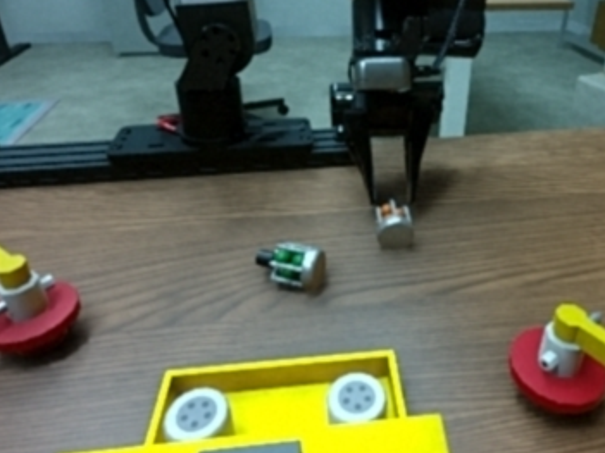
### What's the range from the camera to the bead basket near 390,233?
0.390 meters

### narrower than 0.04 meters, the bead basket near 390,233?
yes

